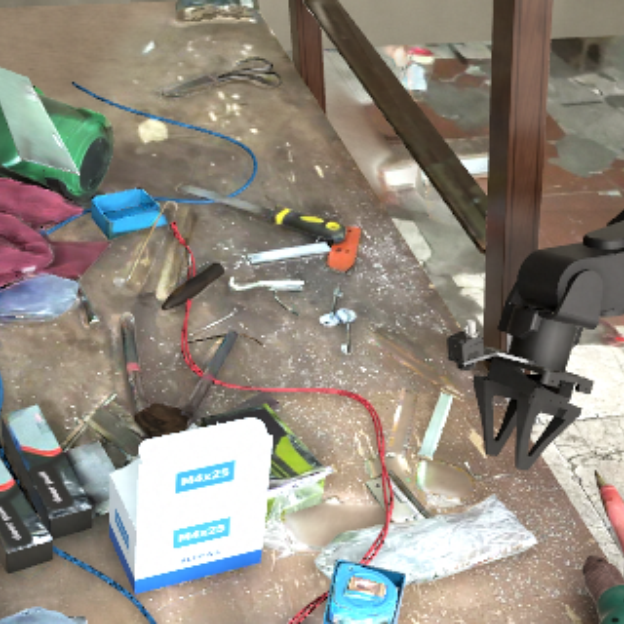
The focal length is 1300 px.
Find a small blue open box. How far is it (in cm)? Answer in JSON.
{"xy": [114, 225], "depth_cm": 169.3}
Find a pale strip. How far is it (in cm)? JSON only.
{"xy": [428, 445], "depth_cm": 139.3}
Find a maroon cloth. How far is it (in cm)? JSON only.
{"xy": [16, 244], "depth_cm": 163.3}
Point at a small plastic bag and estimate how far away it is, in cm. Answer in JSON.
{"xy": [24, 301], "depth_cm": 154.5}
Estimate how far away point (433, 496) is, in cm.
133.6
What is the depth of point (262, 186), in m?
1.840
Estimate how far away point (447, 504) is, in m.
1.328
